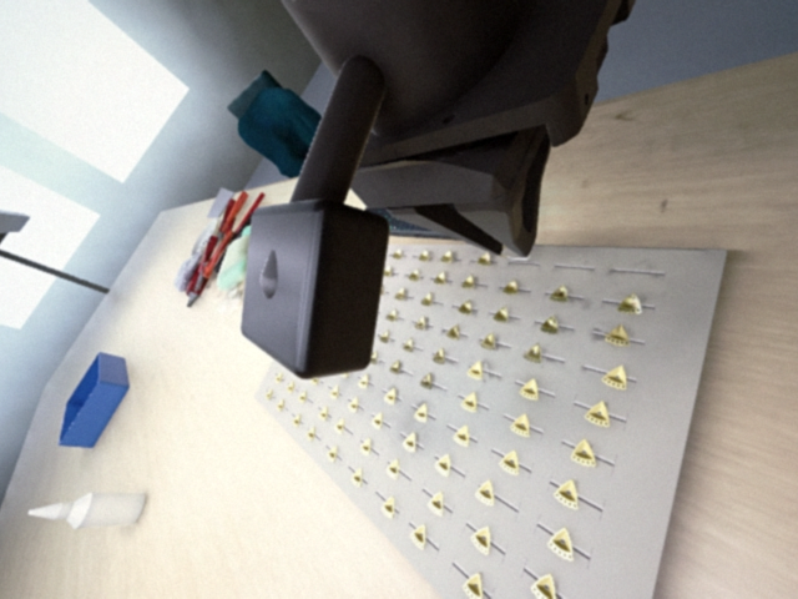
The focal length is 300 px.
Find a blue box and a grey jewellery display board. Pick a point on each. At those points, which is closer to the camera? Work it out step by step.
Blue box: at (91, 397), depth ≈ 61.7 cm
Grey jewellery display board: at (652, 444), depth ≈ 12.1 cm
Depths: 12.1 < 61.7
Closer: grey jewellery display board
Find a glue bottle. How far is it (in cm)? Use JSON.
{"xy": [96, 514], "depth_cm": 35.1}
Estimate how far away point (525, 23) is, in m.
0.09
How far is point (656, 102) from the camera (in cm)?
19.7
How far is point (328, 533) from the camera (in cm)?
20.9
